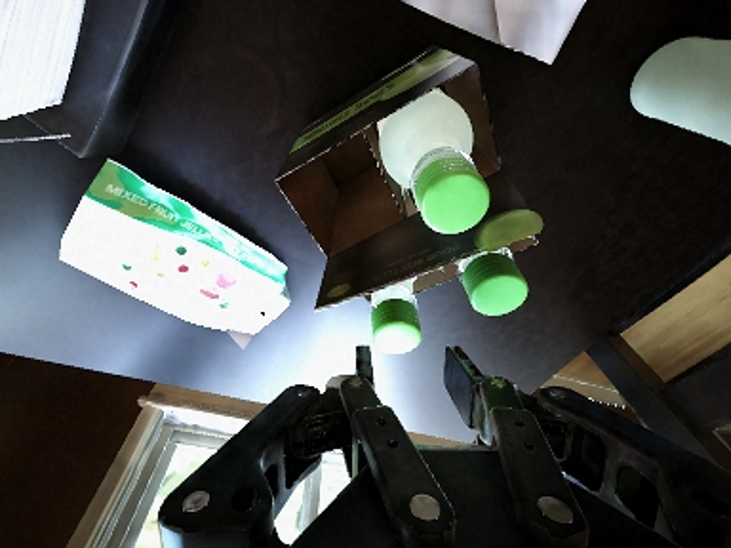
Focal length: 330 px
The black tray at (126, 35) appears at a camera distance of 0.196 m.
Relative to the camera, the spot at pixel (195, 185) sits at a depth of 0.291 m.
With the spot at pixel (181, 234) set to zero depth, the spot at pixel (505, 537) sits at -0.238 m.
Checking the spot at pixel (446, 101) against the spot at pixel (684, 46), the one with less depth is the spot at pixel (446, 101).
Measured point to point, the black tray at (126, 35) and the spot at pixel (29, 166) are 0.177 m apart.
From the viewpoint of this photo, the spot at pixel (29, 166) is 0.277 m away.
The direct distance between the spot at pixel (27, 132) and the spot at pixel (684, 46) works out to 0.484 m.
